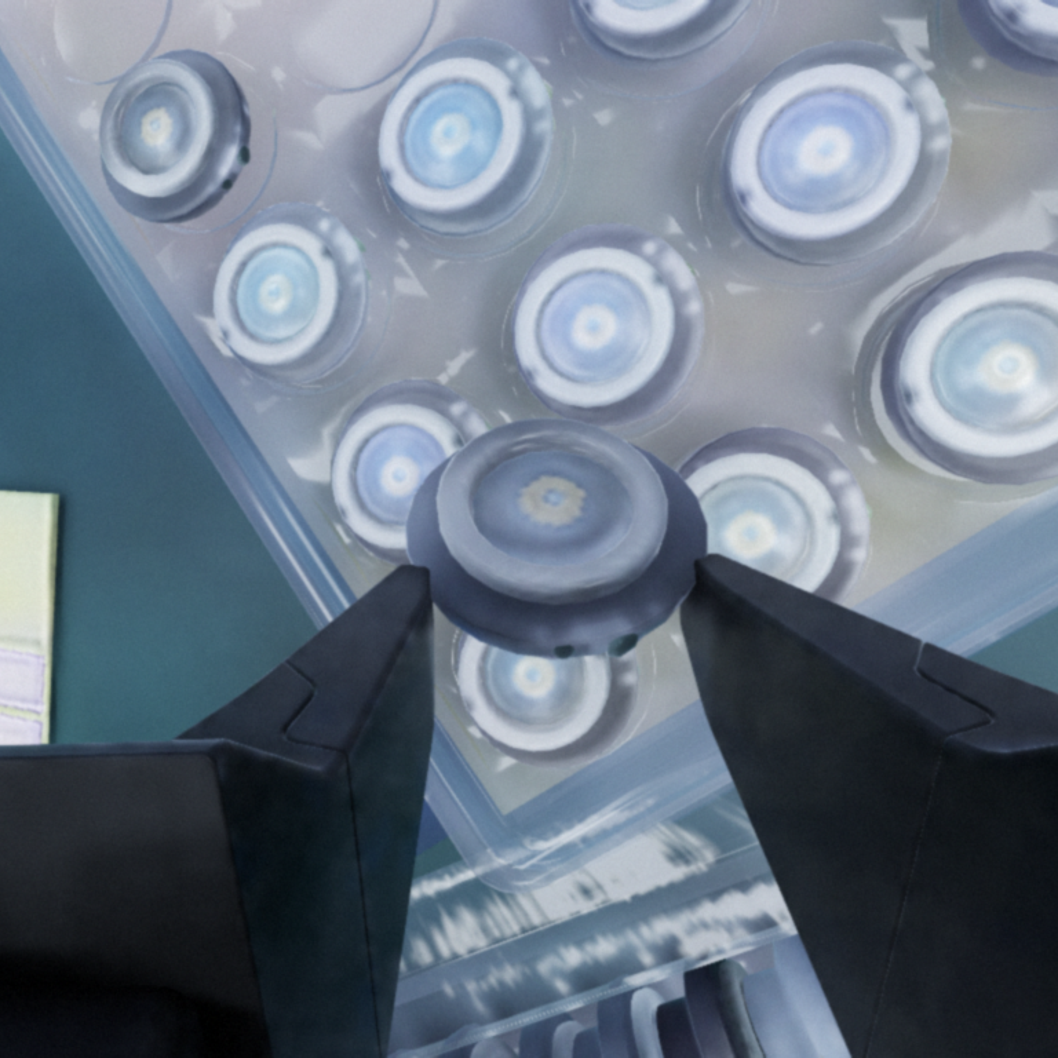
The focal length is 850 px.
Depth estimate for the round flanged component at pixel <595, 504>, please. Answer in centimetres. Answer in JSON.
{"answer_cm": 11.0}
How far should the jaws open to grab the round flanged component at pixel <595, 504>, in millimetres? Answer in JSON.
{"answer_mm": 38}
